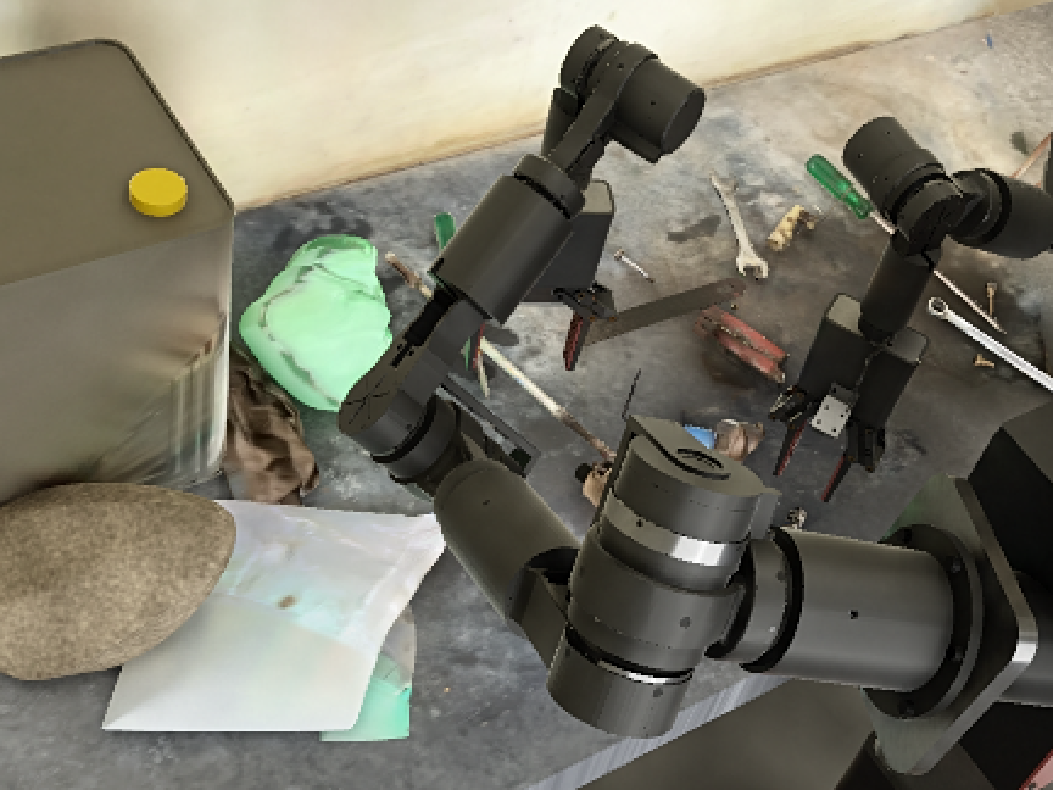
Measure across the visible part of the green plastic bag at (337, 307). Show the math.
Real span ≈ 14.9 cm
Edge pixels: (275, 379), (375, 264)
Apparent span = sqrt((375 - 275)^2 + (379 - 264)^2) = 152 px
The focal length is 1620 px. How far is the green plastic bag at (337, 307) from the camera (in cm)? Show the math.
Depth = focal length * real span / apparent span = 1620 * 14.9 / 152 = 158.8 cm
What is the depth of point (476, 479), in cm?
115.1
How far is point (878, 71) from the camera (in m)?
2.219
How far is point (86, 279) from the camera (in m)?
1.259
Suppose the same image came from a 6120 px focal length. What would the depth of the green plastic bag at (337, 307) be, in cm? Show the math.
Depth = focal length * real span / apparent span = 6120 * 14.9 / 152 = 599.9 cm
